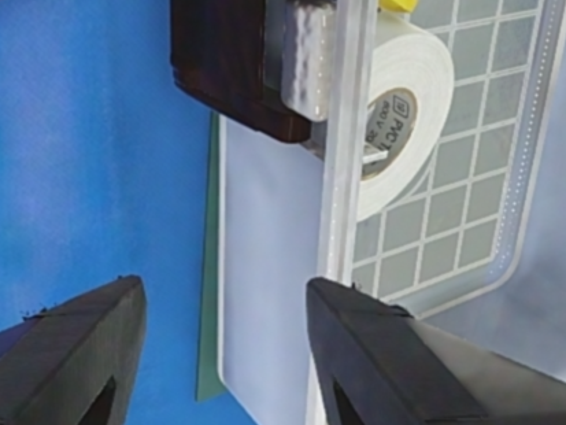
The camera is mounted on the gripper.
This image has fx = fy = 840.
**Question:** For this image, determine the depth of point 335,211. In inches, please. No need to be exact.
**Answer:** 9 inches.

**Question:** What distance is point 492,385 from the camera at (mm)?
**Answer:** 99 millimetres.

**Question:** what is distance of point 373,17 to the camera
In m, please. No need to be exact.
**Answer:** 0.19 metres.

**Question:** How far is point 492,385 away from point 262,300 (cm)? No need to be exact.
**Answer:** 18 centimetres.

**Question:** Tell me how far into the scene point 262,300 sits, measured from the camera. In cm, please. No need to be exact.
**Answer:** 27 centimetres.

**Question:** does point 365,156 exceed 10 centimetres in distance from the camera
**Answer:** Yes.

